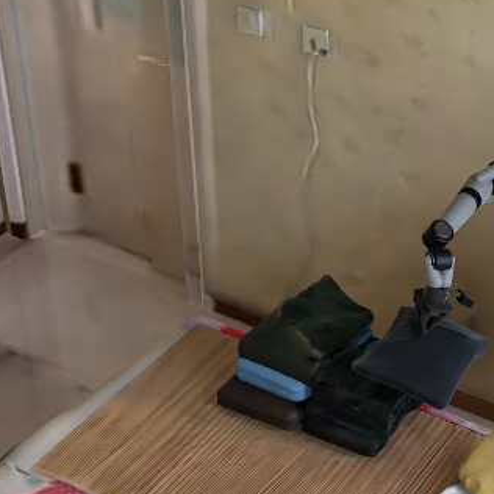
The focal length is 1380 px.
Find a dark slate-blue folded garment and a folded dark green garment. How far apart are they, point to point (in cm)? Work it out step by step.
Dark slate-blue folded garment: at (433, 374), depth ≈ 340.2 cm
Folded dark green garment: at (327, 313), depth ≈ 375.1 cm
Offset across the image ≈ 29.6 cm
Depth offset = 375.1 − 340.2 = 34.9 cm
Total distance = √(offset across the image² + depth offset²) = √(29.6² + 34.9²) = 45.8 cm
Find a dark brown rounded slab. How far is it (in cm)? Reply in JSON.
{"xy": [264, 411], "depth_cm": 364.9}
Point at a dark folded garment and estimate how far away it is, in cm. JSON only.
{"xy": [369, 444], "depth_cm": 353.7}
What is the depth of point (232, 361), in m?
3.915
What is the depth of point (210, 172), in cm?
470.6
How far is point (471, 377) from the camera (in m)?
4.491
